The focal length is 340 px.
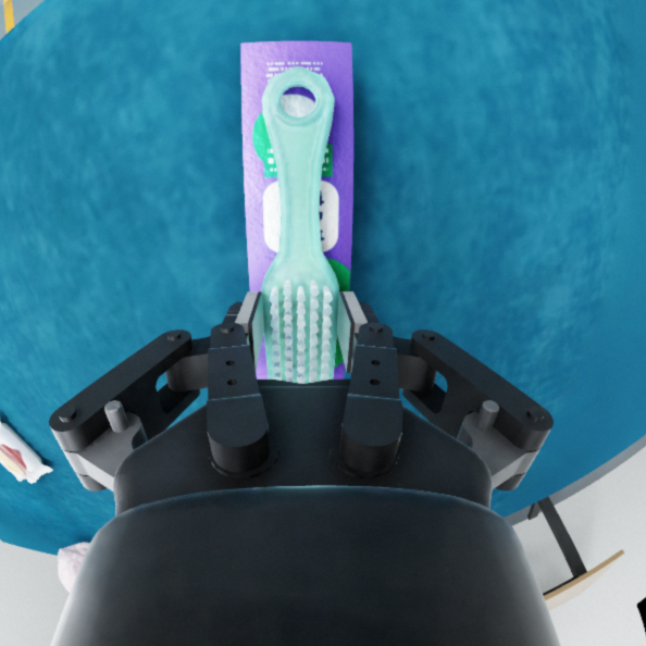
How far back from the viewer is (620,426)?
325mm

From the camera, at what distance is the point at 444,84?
0.517 ft

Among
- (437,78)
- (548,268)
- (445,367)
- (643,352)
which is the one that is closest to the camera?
(445,367)

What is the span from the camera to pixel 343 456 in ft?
0.21

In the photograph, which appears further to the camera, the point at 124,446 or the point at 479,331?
the point at 479,331

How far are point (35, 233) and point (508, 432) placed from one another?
290 millimetres

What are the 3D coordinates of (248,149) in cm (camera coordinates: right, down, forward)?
(-3.2, -7.8, 13.5)

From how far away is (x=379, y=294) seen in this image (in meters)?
0.21

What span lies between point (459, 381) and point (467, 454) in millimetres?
31

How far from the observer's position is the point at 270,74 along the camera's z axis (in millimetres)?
120

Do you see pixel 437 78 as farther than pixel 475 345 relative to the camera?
No

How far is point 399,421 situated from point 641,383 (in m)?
0.46

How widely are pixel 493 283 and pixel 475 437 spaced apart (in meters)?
0.17

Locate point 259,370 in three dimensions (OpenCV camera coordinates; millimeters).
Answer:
(-36, 27, 186)

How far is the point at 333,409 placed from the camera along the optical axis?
0.263 ft

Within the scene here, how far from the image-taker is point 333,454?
6.5 cm

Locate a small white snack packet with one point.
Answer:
(1, 449)

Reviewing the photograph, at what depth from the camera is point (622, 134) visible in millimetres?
167
